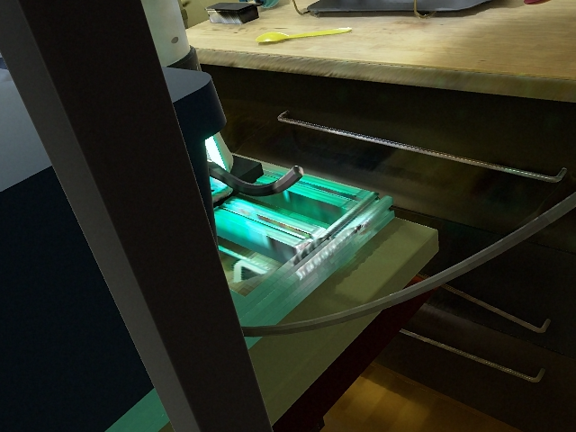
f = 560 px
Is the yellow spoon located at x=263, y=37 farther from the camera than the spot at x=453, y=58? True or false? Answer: True.
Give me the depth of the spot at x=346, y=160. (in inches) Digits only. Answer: 37.4
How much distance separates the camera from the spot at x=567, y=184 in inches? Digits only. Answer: 28.2
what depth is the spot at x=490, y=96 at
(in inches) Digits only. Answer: 28.4
